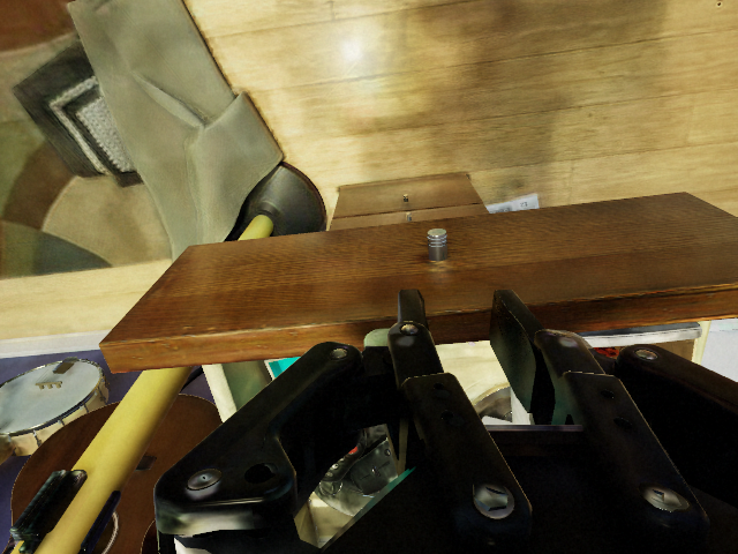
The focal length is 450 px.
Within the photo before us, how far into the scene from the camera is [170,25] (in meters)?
1.078

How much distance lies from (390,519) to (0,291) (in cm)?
186.2

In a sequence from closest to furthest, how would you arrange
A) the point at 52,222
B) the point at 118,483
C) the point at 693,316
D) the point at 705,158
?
1. the point at 693,316
2. the point at 118,483
3. the point at 705,158
4. the point at 52,222

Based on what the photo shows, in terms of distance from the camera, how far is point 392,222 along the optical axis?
0.998 metres

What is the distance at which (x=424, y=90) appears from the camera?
1.180m

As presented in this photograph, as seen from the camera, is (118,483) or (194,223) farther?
(194,223)

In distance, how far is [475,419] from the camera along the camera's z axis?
8.5cm

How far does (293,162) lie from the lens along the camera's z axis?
127.2cm

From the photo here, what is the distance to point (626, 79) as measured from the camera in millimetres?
1158

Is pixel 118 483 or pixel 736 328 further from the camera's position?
pixel 736 328

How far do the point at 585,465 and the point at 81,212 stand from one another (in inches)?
61.58

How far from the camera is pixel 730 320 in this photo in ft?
3.993

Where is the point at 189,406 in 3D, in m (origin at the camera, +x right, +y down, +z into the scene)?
(-0.350, 0.253, 0.885)

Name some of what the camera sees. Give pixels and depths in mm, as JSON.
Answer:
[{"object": "drawer", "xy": [438, 195], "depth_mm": 1118}, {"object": "gray cloth", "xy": [201, 141], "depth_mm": 1121}, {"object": "yellow post", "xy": [58, 523], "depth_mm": 461}]

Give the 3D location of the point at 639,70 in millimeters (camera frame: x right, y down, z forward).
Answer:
(685, -522, 1149)

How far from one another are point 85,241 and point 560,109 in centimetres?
142.7

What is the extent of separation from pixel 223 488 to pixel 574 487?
5.9cm

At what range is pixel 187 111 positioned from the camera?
3.672 ft
